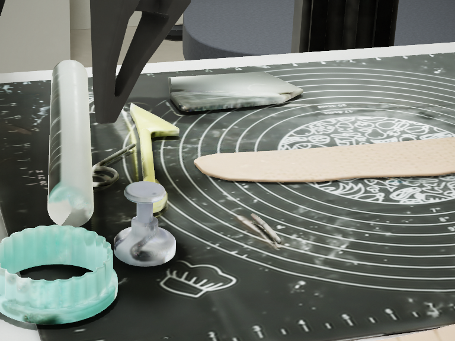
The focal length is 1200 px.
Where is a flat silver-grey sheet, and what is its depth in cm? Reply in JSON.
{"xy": [226, 91], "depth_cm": 90.9}
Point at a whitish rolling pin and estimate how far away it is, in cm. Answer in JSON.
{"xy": [64, 121], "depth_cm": 78.8}
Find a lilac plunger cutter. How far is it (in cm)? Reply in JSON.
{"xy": [146, 242], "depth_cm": 67.2}
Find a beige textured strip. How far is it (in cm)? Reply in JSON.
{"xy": [358, 158], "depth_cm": 81.5}
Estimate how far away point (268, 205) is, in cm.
75.4
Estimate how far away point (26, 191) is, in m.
0.76
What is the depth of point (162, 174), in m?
0.79
